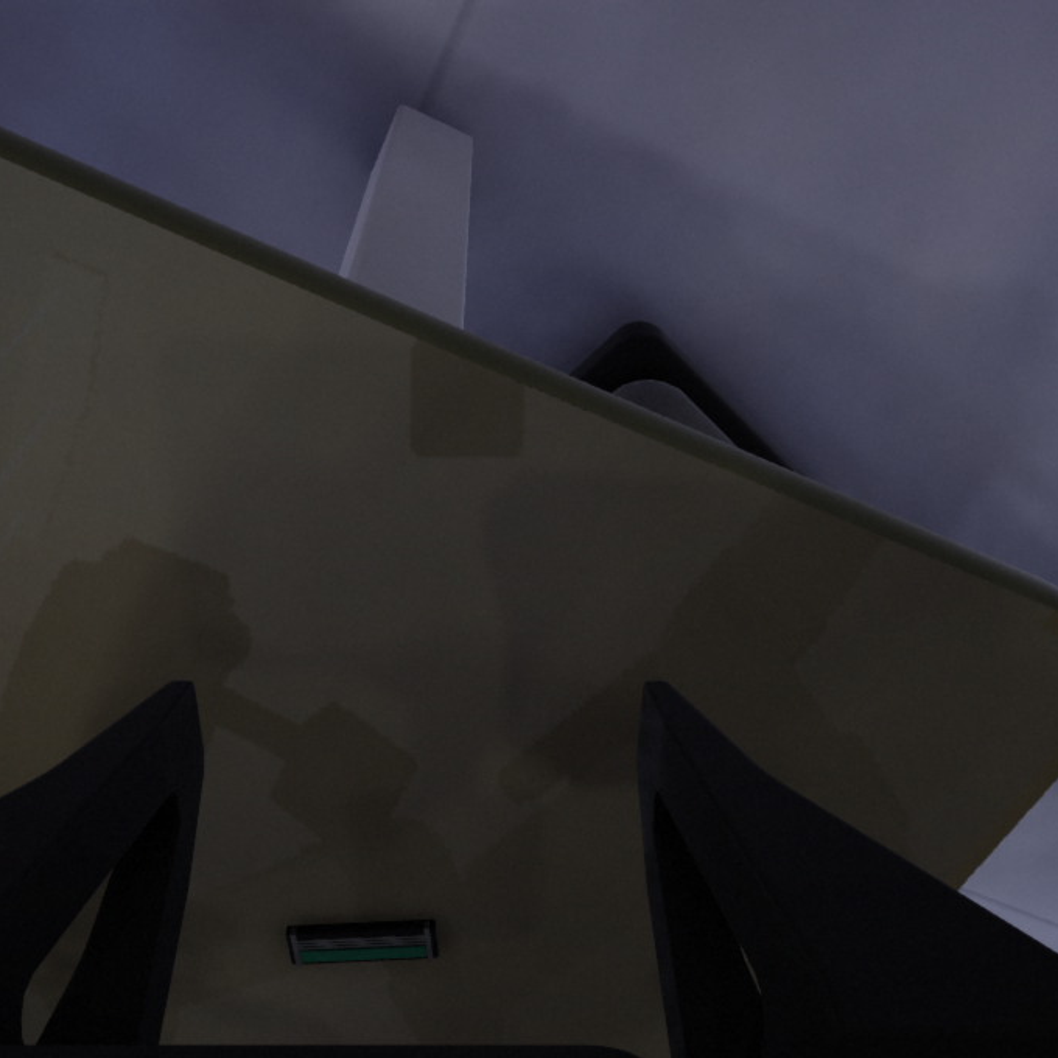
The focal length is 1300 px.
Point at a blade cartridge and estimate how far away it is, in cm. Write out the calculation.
Location: (335, 942)
Endpoints: (288, 946), (436, 939)
Span in the image = sqrt((436 - 288)**2 + (946 - 939)**2) = 148 px
Actual span ~ 3.9 cm
Depth = focal length * actual span / span in the image = 1300 * 3.9 / 148 = 34.3 cm
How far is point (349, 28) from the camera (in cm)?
92.9
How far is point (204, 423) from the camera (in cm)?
26.6
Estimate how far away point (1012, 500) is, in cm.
111.3
